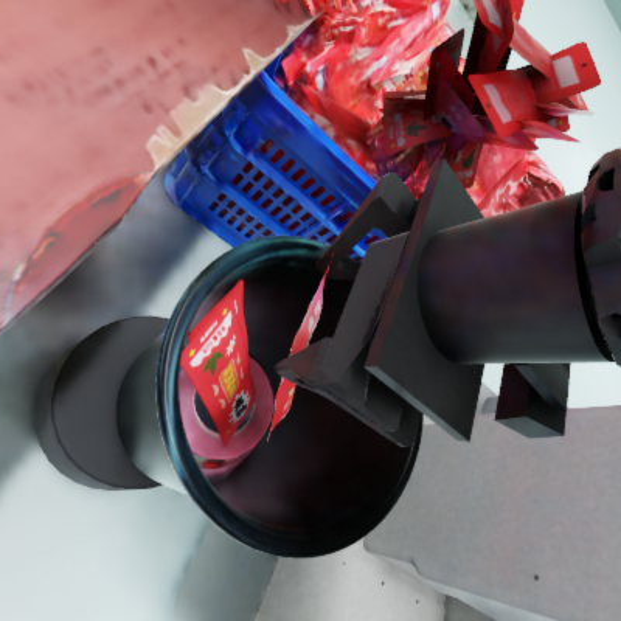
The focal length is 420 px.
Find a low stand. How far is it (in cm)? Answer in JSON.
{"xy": [64, 423], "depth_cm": 45.2}
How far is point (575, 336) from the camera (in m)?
0.124
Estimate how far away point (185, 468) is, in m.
0.259
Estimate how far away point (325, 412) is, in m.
0.496
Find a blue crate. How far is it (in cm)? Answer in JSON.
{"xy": [228, 151], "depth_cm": 61.9}
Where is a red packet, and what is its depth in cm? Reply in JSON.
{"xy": [311, 323], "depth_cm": 24.0}
